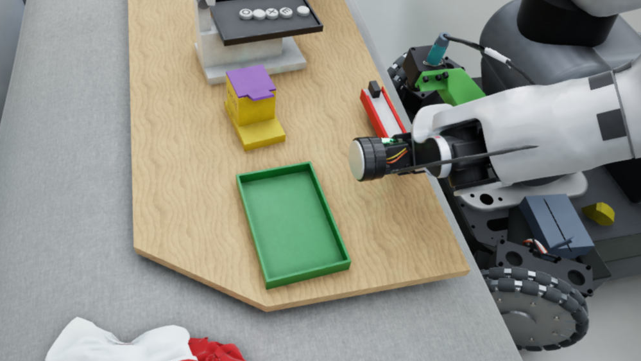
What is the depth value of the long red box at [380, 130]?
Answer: Around 57.6 centimetres.
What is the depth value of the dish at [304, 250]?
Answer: Around 49.9 centimetres.
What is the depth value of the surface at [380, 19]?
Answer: Around 146.9 centimetres.
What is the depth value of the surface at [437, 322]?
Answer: Around 51.1 centimetres.
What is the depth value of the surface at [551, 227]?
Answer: Around 84.4 centimetres.
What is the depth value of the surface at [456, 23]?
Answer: Around 149.8 centimetres.
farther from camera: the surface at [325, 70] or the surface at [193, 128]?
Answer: The surface at [325, 70].
